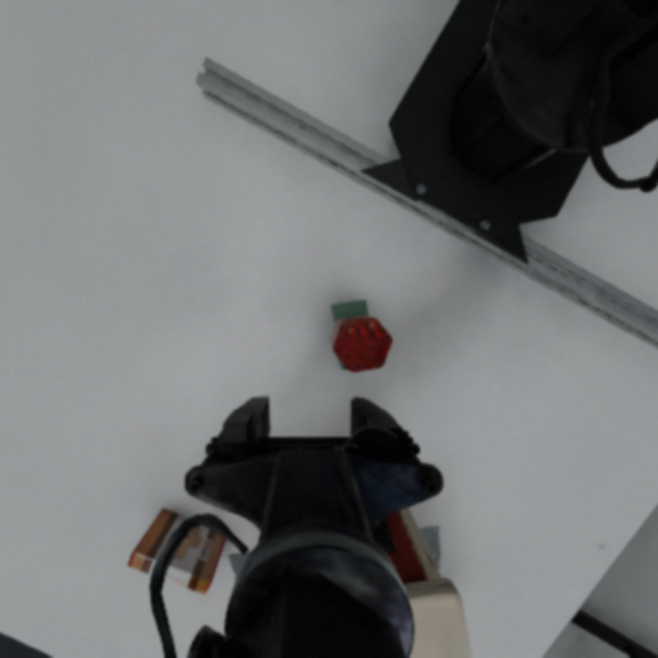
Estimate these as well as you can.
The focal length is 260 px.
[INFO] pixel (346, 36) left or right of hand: Right.
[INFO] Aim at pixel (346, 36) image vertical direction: Up.
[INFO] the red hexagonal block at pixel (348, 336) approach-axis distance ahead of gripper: 0.9 inches.
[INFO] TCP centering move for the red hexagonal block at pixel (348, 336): 1.1 inches to the right / 1.9 inches up.
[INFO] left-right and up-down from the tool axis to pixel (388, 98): 2.8 inches to the right / 10.4 inches up.
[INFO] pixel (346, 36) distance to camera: 9.1 inches.
